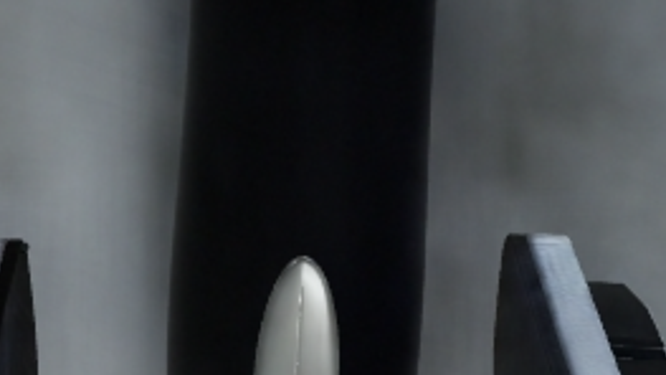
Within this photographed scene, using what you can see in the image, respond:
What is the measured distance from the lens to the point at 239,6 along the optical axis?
0.146 m

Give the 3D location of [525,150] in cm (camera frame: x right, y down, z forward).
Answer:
(2.2, -0.4, 19.1)

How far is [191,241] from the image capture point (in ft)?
0.552

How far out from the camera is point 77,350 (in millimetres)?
207

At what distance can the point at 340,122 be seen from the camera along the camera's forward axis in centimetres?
15.3

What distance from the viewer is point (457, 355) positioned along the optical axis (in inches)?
8.23

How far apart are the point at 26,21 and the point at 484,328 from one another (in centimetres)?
7.0

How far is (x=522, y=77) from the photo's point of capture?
185 millimetres

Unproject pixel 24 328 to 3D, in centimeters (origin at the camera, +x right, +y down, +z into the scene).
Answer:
(-3.3, 1.5, 17.4)

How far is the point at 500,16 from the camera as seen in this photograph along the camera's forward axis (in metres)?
0.180

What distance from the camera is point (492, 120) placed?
0.618 ft
